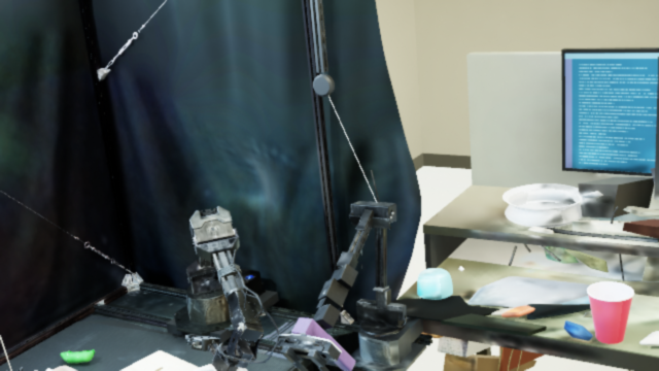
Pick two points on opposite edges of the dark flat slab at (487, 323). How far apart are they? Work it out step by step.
Real size ≈ 21.4 cm
Endpoints: (452, 318), (542, 331)
Size in pixels = √((542 - 452)² + (331 - 318)²) = 91 px
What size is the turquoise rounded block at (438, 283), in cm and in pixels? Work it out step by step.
Real size ≈ 9.0 cm
Endpoints: (417, 283), (452, 283)
Size in pixels = 452 - 417 = 35 px
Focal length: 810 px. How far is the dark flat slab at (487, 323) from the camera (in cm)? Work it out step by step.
Distance = focal length × real size / size in pixels = 810 × 21.4 / 91 = 190.5 cm
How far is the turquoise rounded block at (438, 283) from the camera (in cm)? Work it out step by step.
Distance = focal length × real size / size in pixels = 810 × 9.0 / 35 = 208.3 cm
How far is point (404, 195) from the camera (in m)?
2.087
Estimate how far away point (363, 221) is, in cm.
180.8
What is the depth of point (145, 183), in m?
2.396
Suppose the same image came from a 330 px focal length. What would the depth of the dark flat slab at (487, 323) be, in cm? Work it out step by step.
Distance = focal length × real size / size in pixels = 330 × 21.4 / 91 = 77.6 cm
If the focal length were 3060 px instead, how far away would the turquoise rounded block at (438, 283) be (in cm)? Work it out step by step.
Distance = focal length × real size / size in pixels = 3060 × 9.0 / 35 = 786.9 cm
